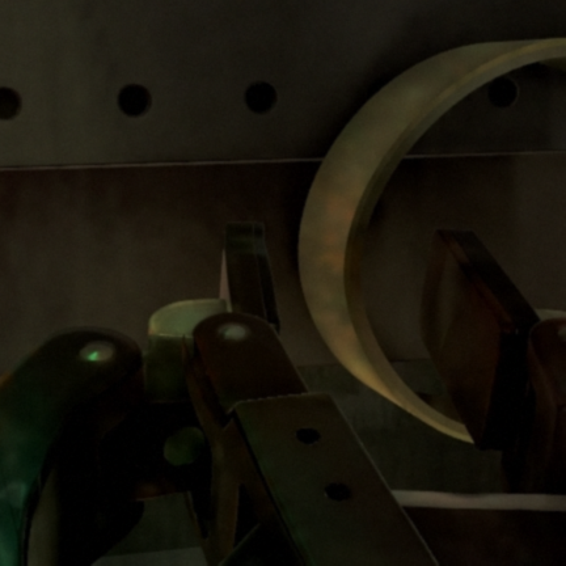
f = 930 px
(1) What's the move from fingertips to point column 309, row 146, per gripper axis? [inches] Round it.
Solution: Looks like 0 inches left, 1 inch up and 1 inch forward.
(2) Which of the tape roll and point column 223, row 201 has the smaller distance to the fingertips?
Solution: The answer is the tape roll.
